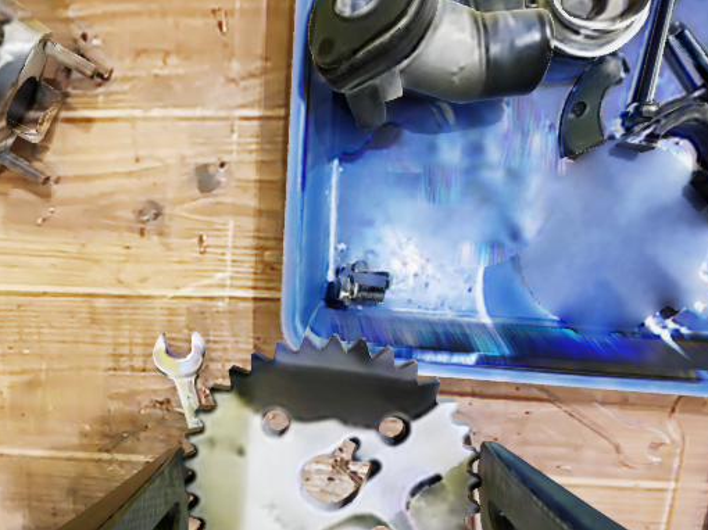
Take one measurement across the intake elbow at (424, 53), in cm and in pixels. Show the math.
Actual size ≈ 10.1 cm
Edges: (312, 53), (552, 53)
Apparent size = 552 - 312 = 240 px
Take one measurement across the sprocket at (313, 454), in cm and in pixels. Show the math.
Actual size ≈ 7.1 cm
Edges: (183, 454), (480, 454)
Apparent size = 480 - 183 = 297 px
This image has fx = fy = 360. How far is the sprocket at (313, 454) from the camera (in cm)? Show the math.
Depth = focal length · actual size / apparent size = 360 · 7.1 / 297 = 8.6 cm
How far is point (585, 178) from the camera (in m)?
0.18
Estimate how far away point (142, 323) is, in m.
0.21
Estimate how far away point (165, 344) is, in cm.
20.2
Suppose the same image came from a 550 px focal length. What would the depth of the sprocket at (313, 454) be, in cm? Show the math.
Depth = focal length · actual size / apparent size = 550 · 7.1 / 297 = 13.1 cm
